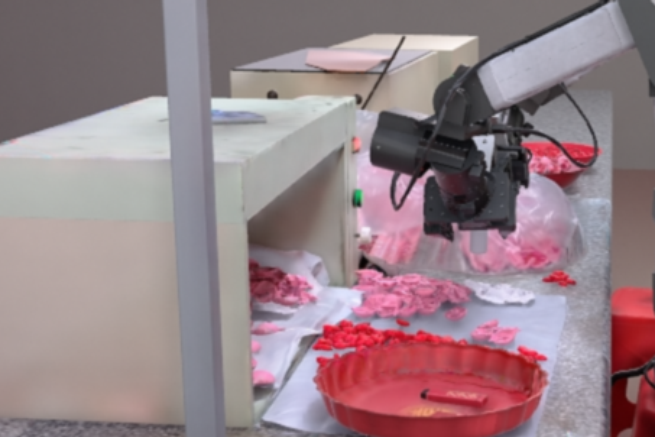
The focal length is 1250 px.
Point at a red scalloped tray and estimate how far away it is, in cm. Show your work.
Position in the image: (386, 402)
Endpoints: (320, 392), (542, 392)
Span in the image = 542 - 320 = 222 px
Actual span ≈ 24.3 cm
Distance = focal length × actual span / span in the image = 1250 × 24.3 / 222 = 136.8 cm
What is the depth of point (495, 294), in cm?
184.3
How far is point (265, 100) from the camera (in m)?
1.803
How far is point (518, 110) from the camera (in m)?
1.775
